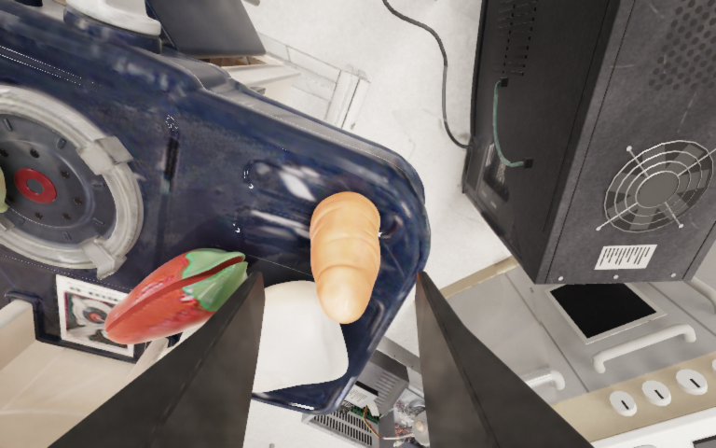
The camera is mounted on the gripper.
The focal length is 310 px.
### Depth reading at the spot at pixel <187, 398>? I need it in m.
Close to 0.063 m.

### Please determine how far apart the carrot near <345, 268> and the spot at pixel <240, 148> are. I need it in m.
Looks like 0.068 m.

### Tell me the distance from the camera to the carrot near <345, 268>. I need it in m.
The camera is 0.096 m from the carrot near <345, 268>.

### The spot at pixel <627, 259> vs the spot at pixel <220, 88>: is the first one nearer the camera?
No

